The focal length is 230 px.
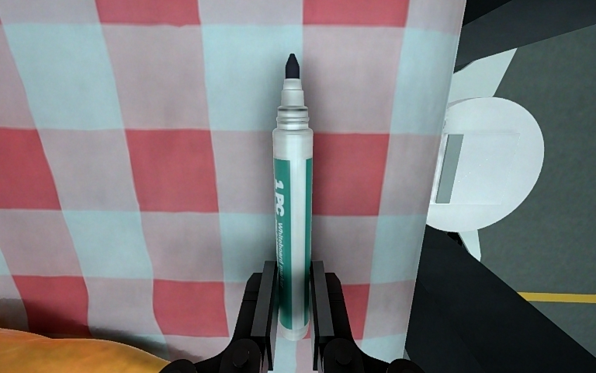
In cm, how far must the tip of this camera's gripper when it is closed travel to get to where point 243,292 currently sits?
3.7

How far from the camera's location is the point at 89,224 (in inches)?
4.77

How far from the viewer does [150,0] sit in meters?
0.090

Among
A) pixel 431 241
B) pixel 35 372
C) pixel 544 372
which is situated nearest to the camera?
pixel 35 372

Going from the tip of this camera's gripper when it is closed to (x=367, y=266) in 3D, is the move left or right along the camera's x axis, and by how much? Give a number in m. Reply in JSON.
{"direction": "right", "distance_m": 0.039}

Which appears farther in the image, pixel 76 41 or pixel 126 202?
pixel 126 202

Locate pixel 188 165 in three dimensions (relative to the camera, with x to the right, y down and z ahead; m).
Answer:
(-0.052, -0.010, 0.110)

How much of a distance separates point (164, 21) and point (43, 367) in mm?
176

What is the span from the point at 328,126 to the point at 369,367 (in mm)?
89

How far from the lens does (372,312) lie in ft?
0.442

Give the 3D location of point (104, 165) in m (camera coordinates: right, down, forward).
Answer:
(-0.093, -0.010, 0.112)

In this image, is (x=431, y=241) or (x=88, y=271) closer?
(x=88, y=271)

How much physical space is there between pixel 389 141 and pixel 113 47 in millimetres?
123

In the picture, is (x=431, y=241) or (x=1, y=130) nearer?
(x=1, y=130)

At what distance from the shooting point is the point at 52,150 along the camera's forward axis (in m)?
0.110

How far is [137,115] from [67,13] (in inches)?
1.69

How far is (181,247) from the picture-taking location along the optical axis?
12.3 cm

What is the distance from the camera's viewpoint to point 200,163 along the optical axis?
0.110m

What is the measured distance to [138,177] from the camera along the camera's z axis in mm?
113

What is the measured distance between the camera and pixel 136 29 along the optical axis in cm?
9.3

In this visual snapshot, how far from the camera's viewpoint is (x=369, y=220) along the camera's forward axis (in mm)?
117

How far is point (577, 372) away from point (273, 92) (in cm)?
41.0

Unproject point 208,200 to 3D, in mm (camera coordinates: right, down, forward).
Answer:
(-45, 7, 115)

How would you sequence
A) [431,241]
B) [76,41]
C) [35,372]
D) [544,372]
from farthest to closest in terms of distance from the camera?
[431,241] > [544,372] > [35,372] > [76,41]

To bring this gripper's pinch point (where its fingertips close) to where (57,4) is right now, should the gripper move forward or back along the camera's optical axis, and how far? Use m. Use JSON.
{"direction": "back", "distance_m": 0.019}

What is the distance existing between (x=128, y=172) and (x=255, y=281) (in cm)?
8.0

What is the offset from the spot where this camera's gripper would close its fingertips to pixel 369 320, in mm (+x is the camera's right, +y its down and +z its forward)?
(44, 32, 26)
